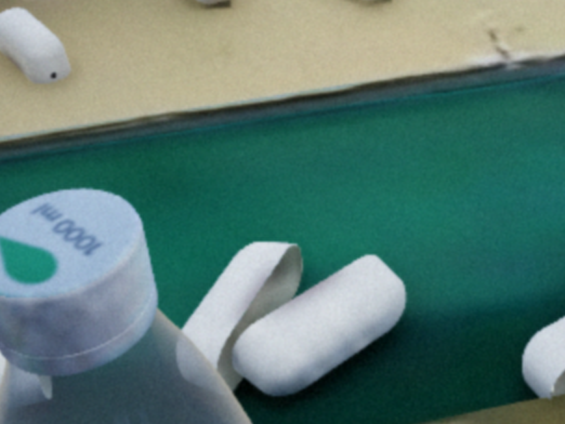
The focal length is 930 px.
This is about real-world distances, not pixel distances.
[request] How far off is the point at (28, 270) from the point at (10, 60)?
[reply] Approx. 697 millimetres
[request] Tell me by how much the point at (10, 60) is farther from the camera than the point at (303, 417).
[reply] Approx. 325 millimetres
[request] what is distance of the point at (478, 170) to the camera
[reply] Approx. 678 millimetres
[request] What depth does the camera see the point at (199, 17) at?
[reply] Approx. 880 millimetres
